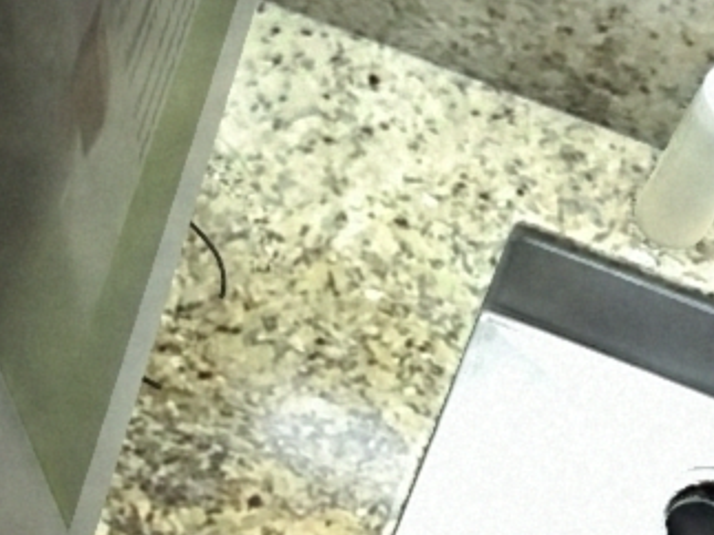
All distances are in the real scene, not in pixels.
direct distance point (653, 345)–point (268, 361) ... 36.2 centimetres.
point (653, 345)/point (215, 527) closer to camera ... Point (215, 527).
d(point (34, 303), point (206, 365)) ... 72.6 centimetres.
deeper object, point (206, 365) vs point (580, 449) ... Point (580, 449).
distance from camera to point (436, 463) ... 99.7 centimetres.
depth to point (34, 303) ... 13.5 centimetres.
